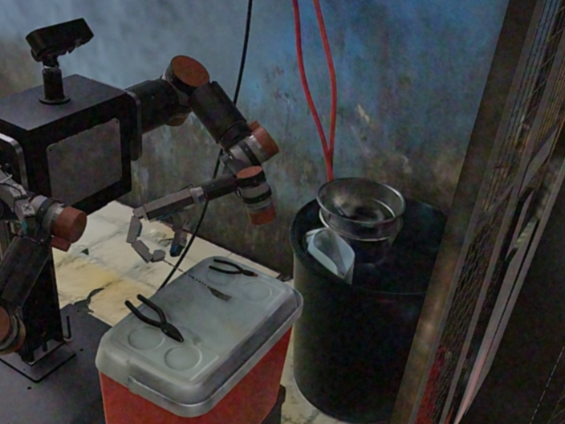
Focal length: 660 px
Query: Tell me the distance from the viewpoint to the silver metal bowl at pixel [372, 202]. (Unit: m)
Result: 2.52
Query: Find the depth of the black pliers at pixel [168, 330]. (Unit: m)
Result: 1.41
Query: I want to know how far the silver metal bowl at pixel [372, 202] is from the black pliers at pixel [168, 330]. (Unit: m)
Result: 1.29
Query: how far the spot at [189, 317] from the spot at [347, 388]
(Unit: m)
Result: 1.12
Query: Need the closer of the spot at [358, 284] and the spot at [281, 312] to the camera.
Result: spot at [281, 312]
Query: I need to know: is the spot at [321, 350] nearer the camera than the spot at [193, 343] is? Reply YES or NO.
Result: NO
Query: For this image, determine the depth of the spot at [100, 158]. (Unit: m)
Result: 1.65
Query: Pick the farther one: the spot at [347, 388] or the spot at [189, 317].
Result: spot at [347, 388]
